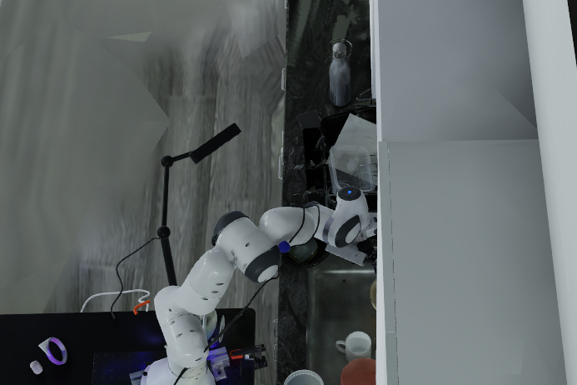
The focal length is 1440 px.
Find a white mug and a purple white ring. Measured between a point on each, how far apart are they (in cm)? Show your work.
White mug: pixel (354, 341), depth ~ 443.8 cm
Purple white ring: pixel (51, 357), depth ~ 436.8 cm
Difference across the image ~ 92.2 cm
Depth difference = 443.8 - 436.8 = 7.0 cm
Total distance = sqrt(difference across the image**2 + depth difference**2) = sqrt(92.2**2 + 7.0**2) = 92.5 cm
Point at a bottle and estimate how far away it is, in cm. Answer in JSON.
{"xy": [339, 84], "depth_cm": 480.7}
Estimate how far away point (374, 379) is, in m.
4.39
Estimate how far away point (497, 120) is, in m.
2.99
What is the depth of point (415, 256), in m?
2.78
